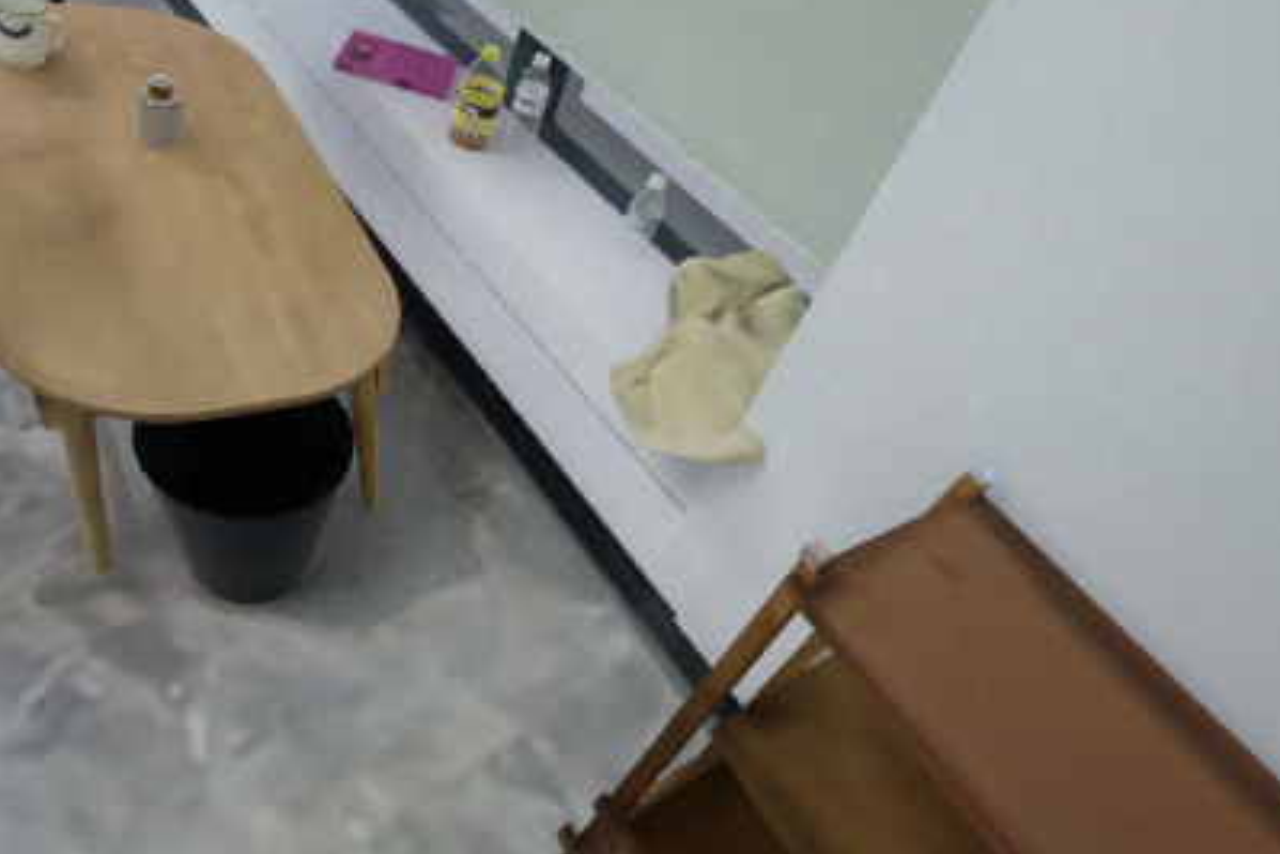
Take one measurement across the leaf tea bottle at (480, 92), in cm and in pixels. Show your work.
Real size ~ 20.8 cm
Edge pixels: (467, 150), (491, 45)
Size in pixels = sqrt((491 - 467)**2 + (150 - 45)**2) = 108 px
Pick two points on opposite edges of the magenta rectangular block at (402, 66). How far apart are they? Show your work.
Real size ~ 25.1 cm
Edge pixels: (340, 48), (454, 81)
Size in pixels = sqrt((454 - 340)**2 + (81 - 48)**2) = 119 px
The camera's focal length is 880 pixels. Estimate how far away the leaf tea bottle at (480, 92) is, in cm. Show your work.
Distance from the camera = focal length * real size / size in pixels = 880 * 20.8 / 108 = 169.5 cm
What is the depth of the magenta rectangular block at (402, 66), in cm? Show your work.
Distance from the camera = focal length * real size / size in pixels = 880 * 25.1 / 119 = 185.6 cm
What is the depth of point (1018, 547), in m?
0.873
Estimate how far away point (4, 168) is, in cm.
122.3
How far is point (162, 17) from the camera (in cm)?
168.9
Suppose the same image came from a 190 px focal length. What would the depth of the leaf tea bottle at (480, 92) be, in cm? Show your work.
Distance from the camera = focal length * real size / size in pixels = 190 * 20.8 / 108 = 36.6 cm
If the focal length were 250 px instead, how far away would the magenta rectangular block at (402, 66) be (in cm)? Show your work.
Distance from the camera = focal length * real size / size in pixels = 250 * 25.1 / 119 = 52.7 cm
